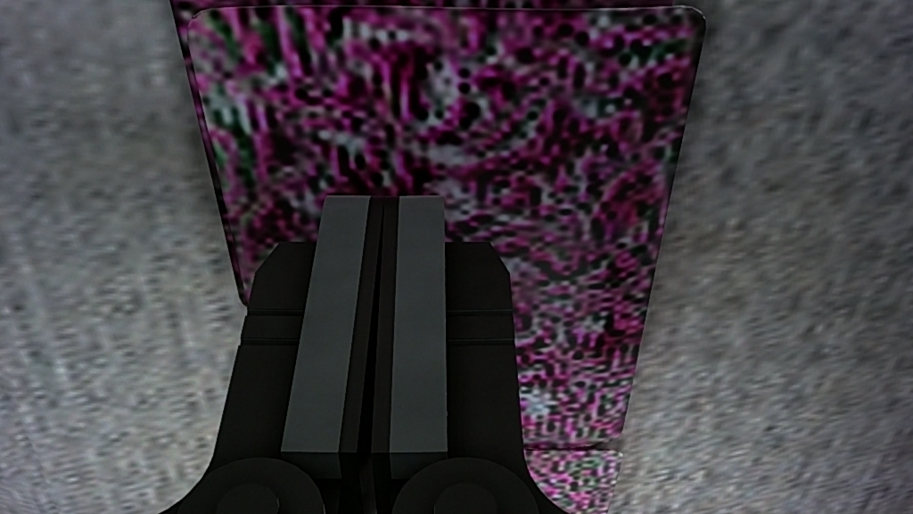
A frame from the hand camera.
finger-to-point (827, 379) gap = 8.6 cm.
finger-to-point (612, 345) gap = 4.8 cm.
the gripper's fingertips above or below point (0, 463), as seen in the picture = Above.
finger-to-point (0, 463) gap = 10.4 cm.
